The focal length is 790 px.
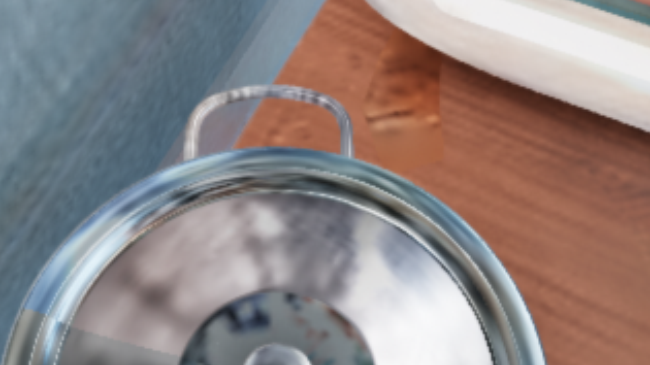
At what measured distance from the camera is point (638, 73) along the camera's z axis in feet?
0.69

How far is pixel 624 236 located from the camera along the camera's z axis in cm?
22.4

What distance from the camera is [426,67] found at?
250mm

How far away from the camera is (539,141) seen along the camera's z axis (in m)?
0.24

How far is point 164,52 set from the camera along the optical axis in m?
0.35

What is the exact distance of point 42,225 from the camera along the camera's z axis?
30.7 cm

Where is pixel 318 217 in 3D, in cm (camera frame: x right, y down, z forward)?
(-0.1, 0.7, 15.9)

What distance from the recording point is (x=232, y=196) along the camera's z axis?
0.525ft

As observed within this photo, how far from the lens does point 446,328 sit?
149 millimetres

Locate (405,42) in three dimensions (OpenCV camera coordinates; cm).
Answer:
(2.5, -4.3, 25.4)

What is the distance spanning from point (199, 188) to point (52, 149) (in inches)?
6.27
